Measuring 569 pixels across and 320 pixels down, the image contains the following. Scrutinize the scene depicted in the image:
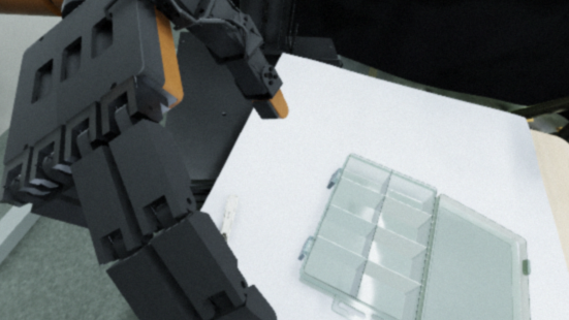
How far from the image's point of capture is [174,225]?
0.511ft

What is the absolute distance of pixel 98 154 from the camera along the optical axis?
166 mm

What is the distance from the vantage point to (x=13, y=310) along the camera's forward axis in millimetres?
865

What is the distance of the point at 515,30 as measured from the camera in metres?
1.272

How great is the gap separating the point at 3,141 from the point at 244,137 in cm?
121.8

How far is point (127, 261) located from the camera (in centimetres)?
15.8

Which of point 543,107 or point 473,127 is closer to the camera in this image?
point 473,127

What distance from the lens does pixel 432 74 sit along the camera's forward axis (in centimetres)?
148.0

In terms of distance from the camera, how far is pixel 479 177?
51.8 cm

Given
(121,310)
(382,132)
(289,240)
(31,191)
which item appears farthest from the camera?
(121,310)

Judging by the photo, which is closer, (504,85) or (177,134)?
(177,134)

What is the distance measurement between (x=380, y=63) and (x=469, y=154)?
1095 millimetres

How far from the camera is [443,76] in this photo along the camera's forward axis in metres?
1.474

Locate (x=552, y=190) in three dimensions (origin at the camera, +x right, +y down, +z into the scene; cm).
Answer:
(45.8, 5.2, 55.0)

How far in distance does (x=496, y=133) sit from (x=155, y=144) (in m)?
0.623

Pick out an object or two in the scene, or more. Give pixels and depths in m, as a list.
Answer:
- clear compartment organizer box (408,249): 0.404 m

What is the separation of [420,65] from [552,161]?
3.234 feet

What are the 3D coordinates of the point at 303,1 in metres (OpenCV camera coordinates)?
(0.085, -0.737, 1.453)
